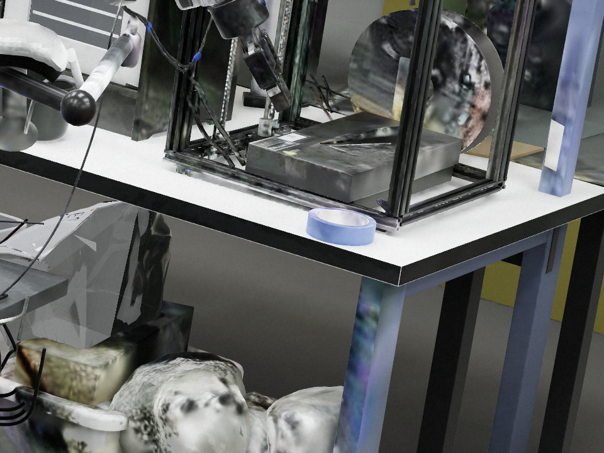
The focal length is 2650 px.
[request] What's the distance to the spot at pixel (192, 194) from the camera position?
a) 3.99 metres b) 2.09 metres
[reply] a
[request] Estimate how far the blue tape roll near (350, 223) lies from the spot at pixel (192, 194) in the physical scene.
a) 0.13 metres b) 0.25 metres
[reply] b
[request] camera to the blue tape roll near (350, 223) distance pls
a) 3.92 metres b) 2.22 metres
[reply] a
